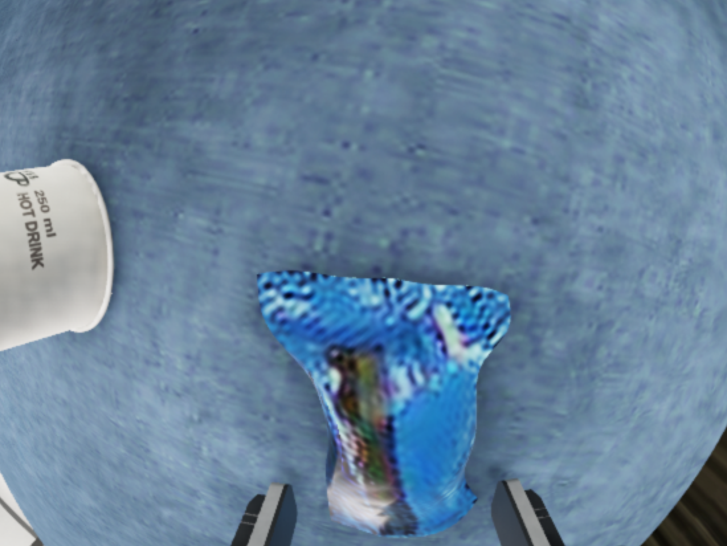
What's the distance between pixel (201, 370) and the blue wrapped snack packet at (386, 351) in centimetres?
7.2 centimeters

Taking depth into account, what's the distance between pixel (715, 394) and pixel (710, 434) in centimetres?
3.7 centimeters

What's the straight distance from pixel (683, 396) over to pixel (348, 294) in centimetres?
17.5 centimeters

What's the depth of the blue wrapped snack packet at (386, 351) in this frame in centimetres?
9.1 centimeters

